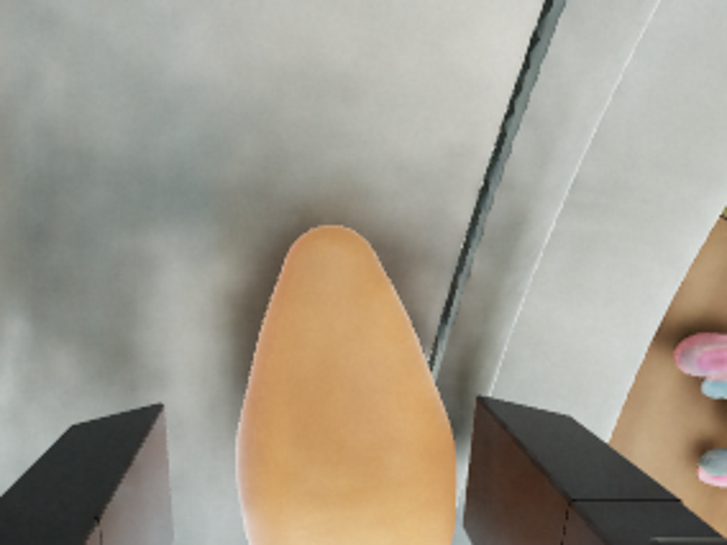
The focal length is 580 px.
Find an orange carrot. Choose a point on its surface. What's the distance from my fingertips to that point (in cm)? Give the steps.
Where the fingertips would meet: at (322, 462), depth ≈ 9.3 cm
Orange carrot: at (318, 426), depth ≈ 7.5 cm
Forward = object depth - fingertip depth = 7.5 - 9.3 = -1.8 cm
Right of the fingertips ≈ -0.1 cm
Down from the fingertips ≈ -1.1 cm
Straight-line distance = √(forward² + right² + down²) = √((-1.8)² + (-0.1)² + (-1.1)²) = 2.1 cm
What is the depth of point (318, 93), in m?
0.080
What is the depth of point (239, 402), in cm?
10.9
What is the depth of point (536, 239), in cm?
8.7
